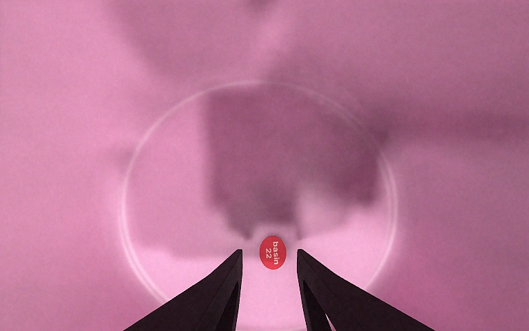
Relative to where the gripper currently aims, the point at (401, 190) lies 8 cm to the right and 4 cm up.
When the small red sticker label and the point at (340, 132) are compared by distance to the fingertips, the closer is the small red sticker label.
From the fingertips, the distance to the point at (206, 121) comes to 9 cm.
